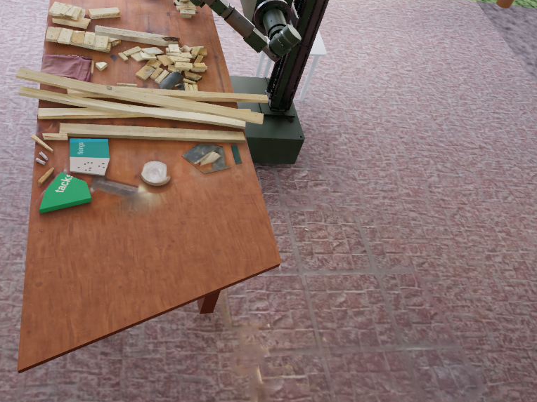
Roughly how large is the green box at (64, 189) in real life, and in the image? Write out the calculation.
Actual size: about 13.7 cm
Opposite edges: (44, 194), (87, 184)
Apparent size = sqrt((87 - 44)^2 + (194 - 184)^2) = 44 px
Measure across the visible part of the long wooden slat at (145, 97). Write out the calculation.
Actual size: about 93.3 cm
Opposite edges: (16, 73), (262, 120)
Apparent size = sqrt((262 - 16)^2 + (120 - 73)^2) = 250 px
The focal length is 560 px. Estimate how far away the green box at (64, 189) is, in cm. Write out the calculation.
Depth = focal length * actual size / apparent size = 560 * 13.7 / 44 = 174.4 cm
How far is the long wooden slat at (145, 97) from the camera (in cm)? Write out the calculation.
Depth = focal length * actual size / apparent size = 560 * 93.3 / 250 = 209.0 cm
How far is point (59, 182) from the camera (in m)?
1.80
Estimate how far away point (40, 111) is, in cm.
201.3
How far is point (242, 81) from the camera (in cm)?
321.9
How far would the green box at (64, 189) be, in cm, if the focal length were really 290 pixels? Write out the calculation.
Depth = focal length * actual size / apparent size = 290 * 13.7 / 44 = 90.3 cm
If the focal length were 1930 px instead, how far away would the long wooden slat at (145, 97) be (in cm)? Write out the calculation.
Depth = focal length * actual size / apparent size = 1930 * 93.3 / 250 = 720.3 cm
